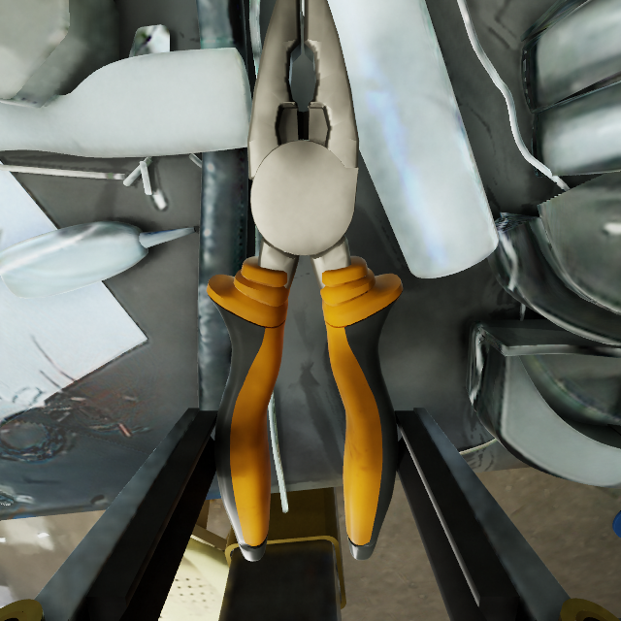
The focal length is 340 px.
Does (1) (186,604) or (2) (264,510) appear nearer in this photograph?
(2) (264,510)

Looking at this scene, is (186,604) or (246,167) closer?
(246,167)

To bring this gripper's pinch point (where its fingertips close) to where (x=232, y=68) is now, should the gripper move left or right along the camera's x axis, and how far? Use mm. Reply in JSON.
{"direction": "left", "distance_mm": 25}

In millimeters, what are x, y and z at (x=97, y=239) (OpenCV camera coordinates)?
(-96, -32, 151)

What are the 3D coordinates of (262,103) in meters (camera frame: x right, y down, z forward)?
(-0.012, -0.051, 0.082)

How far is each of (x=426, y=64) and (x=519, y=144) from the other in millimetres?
59

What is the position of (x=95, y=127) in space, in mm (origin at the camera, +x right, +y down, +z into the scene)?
(-83, -70, 129)

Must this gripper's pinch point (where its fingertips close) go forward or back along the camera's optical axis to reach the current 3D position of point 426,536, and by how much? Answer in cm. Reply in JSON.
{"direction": "back", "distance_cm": 4.4}

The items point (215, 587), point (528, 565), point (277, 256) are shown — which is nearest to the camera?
point (528, 565)

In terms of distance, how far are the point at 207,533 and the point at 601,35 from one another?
37.06 inches

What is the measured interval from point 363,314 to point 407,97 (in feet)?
0.253

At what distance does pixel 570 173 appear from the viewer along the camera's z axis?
0.138m

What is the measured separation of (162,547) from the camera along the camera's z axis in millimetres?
87

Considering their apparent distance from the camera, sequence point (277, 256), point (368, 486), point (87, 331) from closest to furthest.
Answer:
1. point (277, 256)
2. point (368, 486)
3. point (87, 331)

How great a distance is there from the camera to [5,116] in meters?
0.135

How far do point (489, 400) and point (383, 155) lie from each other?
123 millimetres

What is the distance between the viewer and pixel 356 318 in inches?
3.78

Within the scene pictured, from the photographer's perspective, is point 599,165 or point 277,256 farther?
point 599,165

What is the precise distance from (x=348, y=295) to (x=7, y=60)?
14.0 cm

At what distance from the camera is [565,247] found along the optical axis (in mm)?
128

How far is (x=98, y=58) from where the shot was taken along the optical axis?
13.1 cm

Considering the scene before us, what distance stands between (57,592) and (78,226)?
0.459 ft

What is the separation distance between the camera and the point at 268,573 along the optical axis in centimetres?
43.1

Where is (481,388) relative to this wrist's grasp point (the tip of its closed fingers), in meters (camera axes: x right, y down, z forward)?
(0.087, -0.007, 0.028)

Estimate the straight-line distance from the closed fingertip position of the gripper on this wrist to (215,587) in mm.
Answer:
862

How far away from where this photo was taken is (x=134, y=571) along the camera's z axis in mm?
68

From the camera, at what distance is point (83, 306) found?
17.6 centimetres
